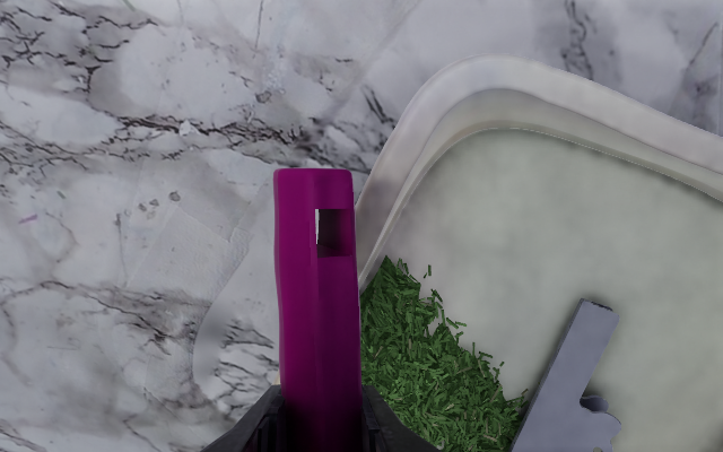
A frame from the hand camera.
i need the depth for the grey bag clip at (558, 432) Answer: It's about 25.5 centimetres away.
Need depth of the purple scoop at (320, 335) from the camera. Answer: Roughly 11.1 centimetres from the viewpoint.
How much distance separates the camera from pixel (446, 351)? Answer: It's roughly 25.9 centimetres from the lens.
60 centimetres: is pixel (97, 206) farther than that from the camera? Return a boolean. Answer: false
Can you tell if pixel (427, 401) is more than 60 centimetres away from the camera? Return a boolean. Answer: false
What is the depth value of pixel (464, 220)? Answer: Looks like 24.0 centimetres.
Let me check the distance from the purple scoop at (320, 335) to the grey bag clip at (558, 432). Answer: Best guess: 20.8 centimetres.
